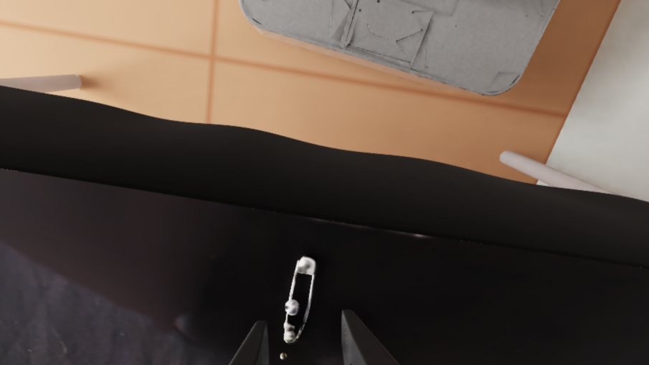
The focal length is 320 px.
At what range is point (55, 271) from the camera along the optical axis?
10.0 cm

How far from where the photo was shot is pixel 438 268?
11.6cm

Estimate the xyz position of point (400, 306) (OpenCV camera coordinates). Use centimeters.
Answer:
(2.6, 4.4, 12.0)

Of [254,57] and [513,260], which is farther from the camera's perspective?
[254,57]

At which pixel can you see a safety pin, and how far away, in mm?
[310,267], 107 mm

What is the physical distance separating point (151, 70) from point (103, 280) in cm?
78.8

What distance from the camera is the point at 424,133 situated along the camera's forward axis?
2.884 feet

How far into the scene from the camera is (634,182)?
2.405 feet

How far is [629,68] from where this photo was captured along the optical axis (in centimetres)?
77.9

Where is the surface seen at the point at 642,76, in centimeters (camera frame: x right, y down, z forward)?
(64.0, -21.6, 75.1)

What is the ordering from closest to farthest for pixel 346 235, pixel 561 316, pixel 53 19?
pixel 346 235 → pixel 561 316 → pixel 53 19

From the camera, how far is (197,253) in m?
0.104

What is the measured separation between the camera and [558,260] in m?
0.120

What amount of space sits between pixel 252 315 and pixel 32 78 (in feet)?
2.522

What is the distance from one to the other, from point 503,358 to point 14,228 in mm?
181

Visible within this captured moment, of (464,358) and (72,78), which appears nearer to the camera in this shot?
(464,358)

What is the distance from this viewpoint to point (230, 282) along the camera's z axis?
0.109 metres

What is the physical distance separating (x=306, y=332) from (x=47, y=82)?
802mm
